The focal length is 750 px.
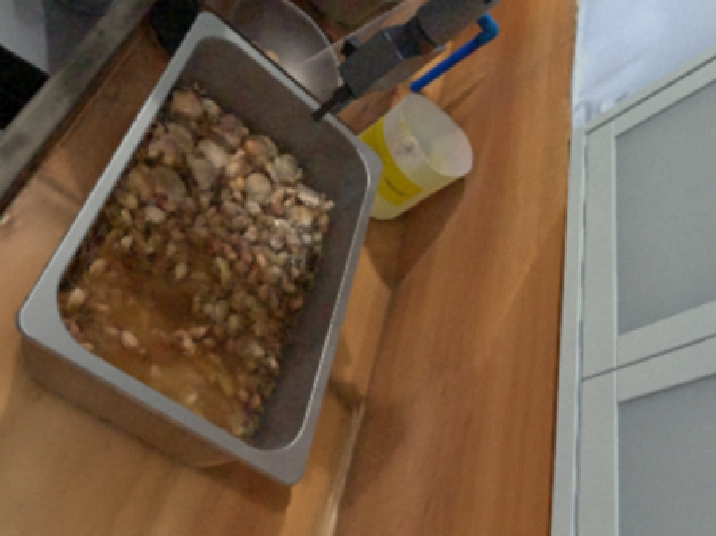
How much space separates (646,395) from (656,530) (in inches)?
5.27

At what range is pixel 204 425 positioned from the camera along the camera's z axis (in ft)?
2.34

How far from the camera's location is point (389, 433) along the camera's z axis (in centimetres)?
98.9

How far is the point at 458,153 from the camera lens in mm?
1259

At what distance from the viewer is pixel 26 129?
2.735ft

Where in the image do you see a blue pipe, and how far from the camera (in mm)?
(438, 68), 1483 mm

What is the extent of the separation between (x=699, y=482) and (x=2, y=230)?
28.62 inches

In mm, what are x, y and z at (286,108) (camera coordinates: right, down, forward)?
(-100, -220, 1044)

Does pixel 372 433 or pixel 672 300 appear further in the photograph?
pixel 372 433

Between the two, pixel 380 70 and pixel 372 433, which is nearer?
pixel 380 70

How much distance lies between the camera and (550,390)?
817mm

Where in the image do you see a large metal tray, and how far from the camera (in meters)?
[321,141], 1.075 meters

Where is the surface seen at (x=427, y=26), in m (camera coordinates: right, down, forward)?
(0.079, -0.275, 0.870)

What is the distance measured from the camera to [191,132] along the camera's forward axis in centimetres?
99.9

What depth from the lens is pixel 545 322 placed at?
0.89 metres

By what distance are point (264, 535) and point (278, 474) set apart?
0.17 meters

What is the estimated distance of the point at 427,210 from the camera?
1291 mm

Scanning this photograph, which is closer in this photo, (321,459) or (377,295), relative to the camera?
(321,459)

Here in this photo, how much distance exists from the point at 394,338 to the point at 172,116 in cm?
45.0
